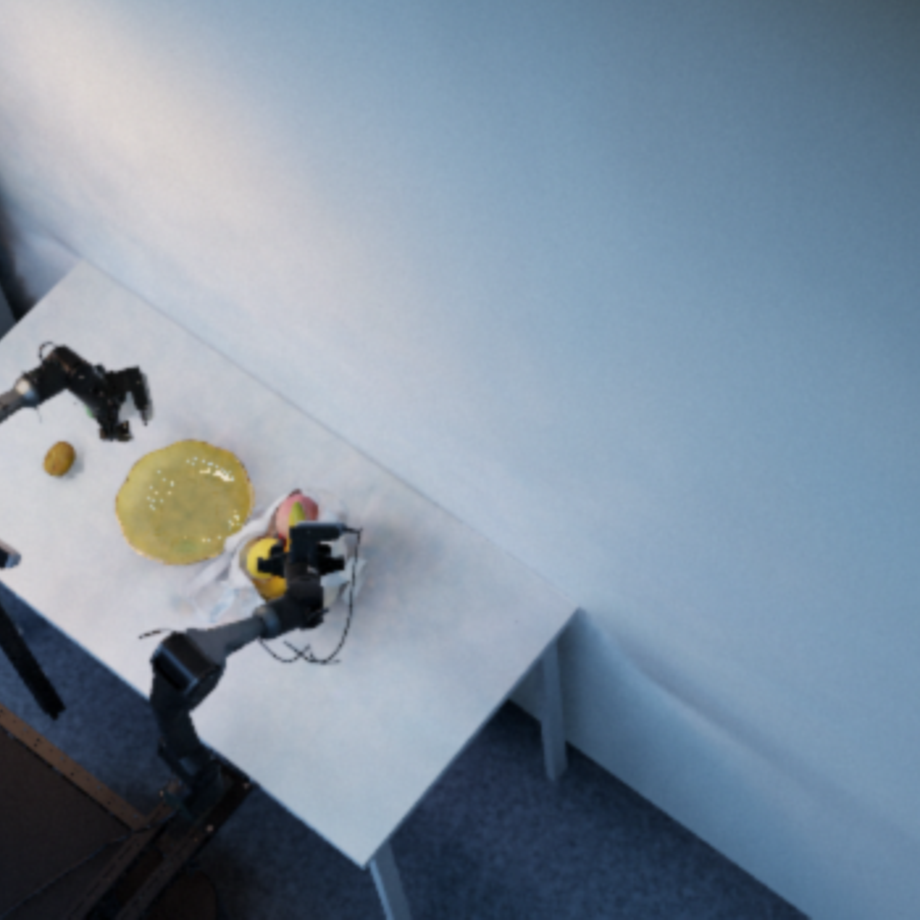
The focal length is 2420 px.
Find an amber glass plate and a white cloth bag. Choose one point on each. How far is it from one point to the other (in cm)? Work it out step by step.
Amber glass plate: at (185, 484), depth ≈ 433.5 cm
White cloth bag: at (337, 506), depth ≈ 414.4 cm
Difference across the image ≈ 27.7 cm
Depth difference = 433.5 − 414.4 = 19.1 cm
Total distance = √(difference across the image² + depth difference²) = √(27.7² + 19.1²) = 33.6 cm
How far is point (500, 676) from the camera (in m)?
4.101
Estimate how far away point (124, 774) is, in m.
4.899
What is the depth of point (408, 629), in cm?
416.1
